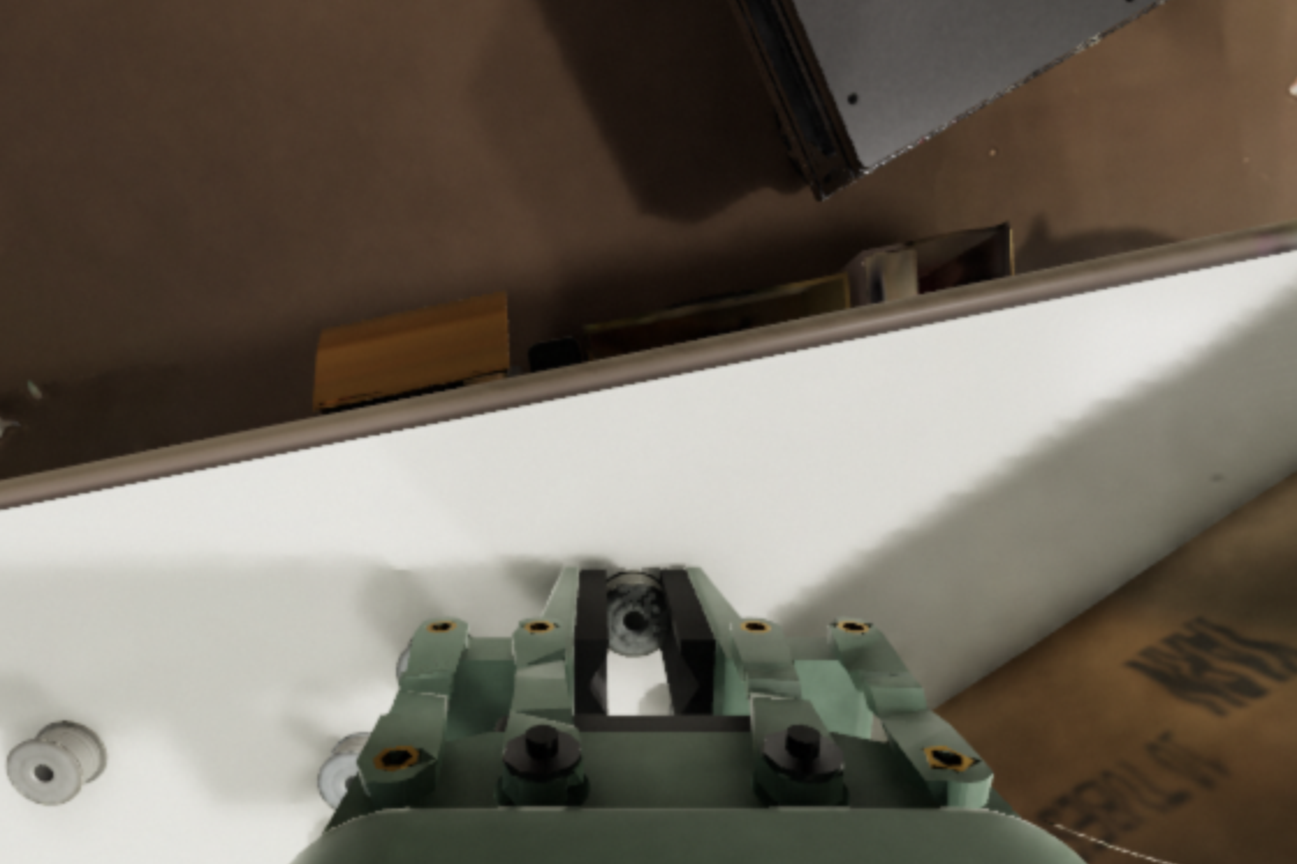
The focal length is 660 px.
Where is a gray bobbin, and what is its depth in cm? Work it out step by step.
Pixel: (77, 749)
Opposite edges: (34, 736), (80, 792)
Apparent span = sqrt((80 - 34)^2 + (792 - 736)^2) = 72 px
Physical span: about 2.1 cm
Depth = focal length * physical span / apparent span = 660 * 2.1 / 72 = 19.2 cm
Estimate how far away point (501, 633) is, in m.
0.197
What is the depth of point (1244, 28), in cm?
91.5
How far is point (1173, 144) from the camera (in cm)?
94.9
